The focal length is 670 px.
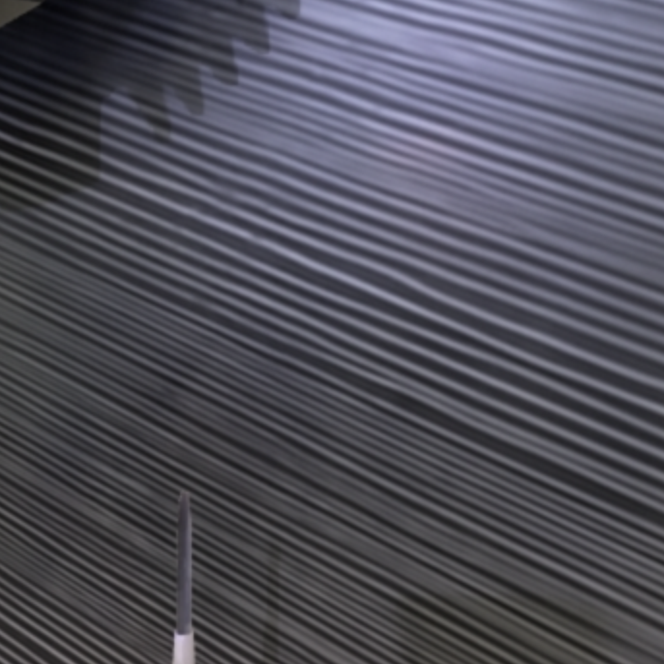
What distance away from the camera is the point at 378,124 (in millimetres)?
123

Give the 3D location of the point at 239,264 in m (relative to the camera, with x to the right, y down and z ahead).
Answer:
(-0.019, -0.012, 0.127)

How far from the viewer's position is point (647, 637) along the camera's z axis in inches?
4.80

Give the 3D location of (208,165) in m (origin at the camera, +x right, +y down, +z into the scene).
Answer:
(-0.025, -0.031, 0.127)

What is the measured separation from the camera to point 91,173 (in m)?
0.13

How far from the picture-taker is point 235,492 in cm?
12.9

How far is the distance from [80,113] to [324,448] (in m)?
0.08

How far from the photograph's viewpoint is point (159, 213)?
12.9cm

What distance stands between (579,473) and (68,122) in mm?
114

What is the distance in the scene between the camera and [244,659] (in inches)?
5.14

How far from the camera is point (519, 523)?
12.3 centimetres

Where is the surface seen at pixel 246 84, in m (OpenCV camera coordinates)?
(-0.017, -0.045, 0.126)

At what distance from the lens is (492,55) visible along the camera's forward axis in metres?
0.12

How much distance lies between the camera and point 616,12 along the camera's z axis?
119 mm
